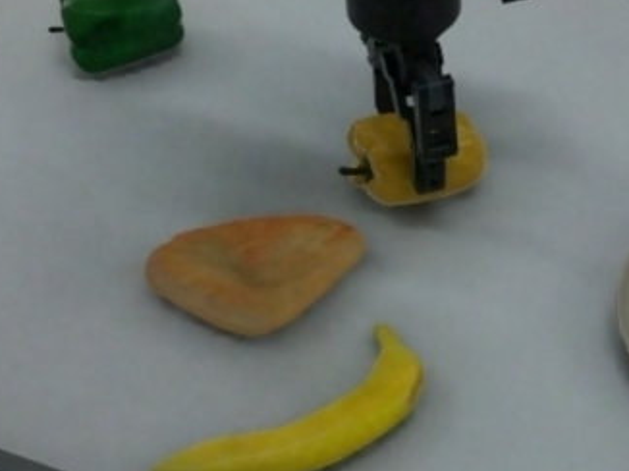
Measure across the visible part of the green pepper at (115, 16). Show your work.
Real span ≈ 9.8 cm
Endpoints: (57, 32), (177, 0)
Apparent span = sqrt((177 - 57)^2 + (32 - 0)^2) = 124 px
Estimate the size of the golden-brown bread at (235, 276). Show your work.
Real span ≈ 13.4 cm
Endpoints: (148, 283), (349, 269)
Apparent span = sqrt((349 - 148)^2 + (283 - 269)^2) = 201 px
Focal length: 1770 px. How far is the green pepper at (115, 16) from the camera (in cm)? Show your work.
Distance = focal length * real span / apparent span = 1770 * 9.8 / 124 = 139.9 cm
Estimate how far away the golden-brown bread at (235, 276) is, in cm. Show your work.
Distance = focal length * real span / apparent span = 1770 * 13.4 / 201 = 118.0 cm
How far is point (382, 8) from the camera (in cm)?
111.0
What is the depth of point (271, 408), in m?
1.120
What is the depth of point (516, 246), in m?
1.204
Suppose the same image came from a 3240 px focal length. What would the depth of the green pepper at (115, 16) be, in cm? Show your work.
Distance = focal length * real span / apparent span = 3240 * 9.8 / 124 = 256.1 cm
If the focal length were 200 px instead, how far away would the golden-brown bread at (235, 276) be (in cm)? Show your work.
Distance = focal length * real span / apparent span = 200 * 13.4 / 201 = 13.3 cm
